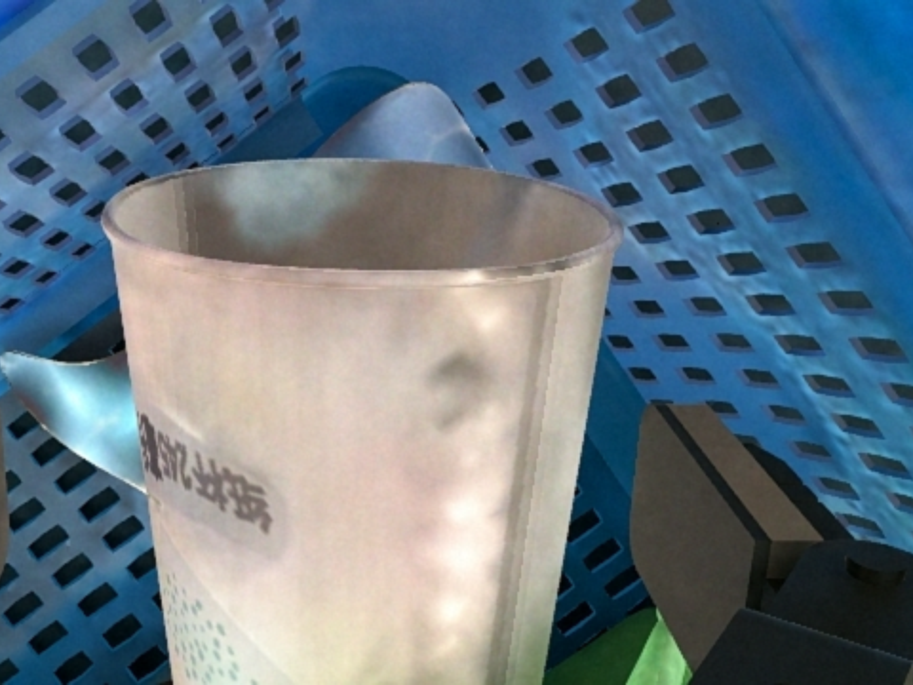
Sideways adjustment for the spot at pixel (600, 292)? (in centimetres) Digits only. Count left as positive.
-3.6

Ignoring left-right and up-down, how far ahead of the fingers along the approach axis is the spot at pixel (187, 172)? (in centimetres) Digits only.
4.8

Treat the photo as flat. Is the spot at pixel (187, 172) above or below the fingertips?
above

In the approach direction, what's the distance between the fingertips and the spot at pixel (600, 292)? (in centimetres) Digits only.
0.9

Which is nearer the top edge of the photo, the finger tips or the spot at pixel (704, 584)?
the finger tips

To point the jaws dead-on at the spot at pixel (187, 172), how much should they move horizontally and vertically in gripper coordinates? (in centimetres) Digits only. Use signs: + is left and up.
[2.0, 2.8]

